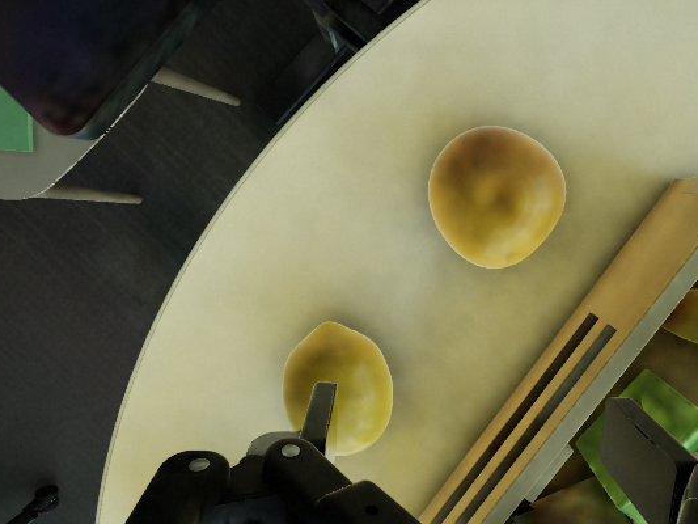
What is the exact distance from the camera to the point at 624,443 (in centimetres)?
14.1

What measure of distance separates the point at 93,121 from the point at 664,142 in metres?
0.308

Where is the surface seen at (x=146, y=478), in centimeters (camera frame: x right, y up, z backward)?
(-11.7, -12.5, -29.9)

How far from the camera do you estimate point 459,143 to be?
0.220 metres

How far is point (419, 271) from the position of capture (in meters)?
0.268

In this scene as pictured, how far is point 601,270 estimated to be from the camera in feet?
0.853

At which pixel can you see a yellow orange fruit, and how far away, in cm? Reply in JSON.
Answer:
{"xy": [502, 173], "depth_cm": 20.5}

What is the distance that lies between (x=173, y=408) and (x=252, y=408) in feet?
0.147

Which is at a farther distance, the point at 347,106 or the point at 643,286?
the point at 347,106

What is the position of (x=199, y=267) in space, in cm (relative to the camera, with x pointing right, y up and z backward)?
(-8.0, -0.3, -27.6)

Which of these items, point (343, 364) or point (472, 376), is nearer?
point (343, 364)

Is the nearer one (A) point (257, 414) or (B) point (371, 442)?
(B) point (371, 442)

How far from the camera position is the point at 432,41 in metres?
0.249

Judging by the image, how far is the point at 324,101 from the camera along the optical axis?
0.845ft

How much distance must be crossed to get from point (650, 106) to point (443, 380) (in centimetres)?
17.1

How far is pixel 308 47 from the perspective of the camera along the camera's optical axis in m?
1.171

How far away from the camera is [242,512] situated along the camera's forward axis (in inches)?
4.16

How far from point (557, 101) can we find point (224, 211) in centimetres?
17.6
